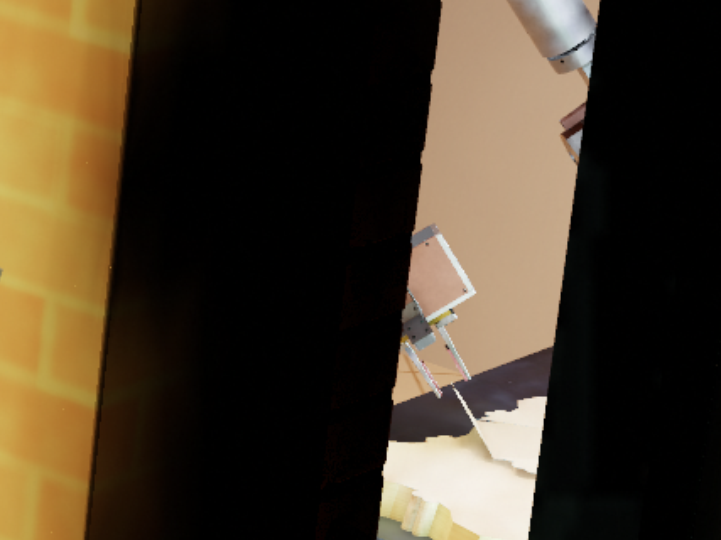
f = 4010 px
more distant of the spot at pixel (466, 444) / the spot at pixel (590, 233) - The spot at pixel (466, 444).
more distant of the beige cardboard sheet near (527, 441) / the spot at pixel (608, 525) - The beige cardboard sheet near (527, 441).
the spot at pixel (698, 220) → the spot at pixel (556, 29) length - 1.38 metres.
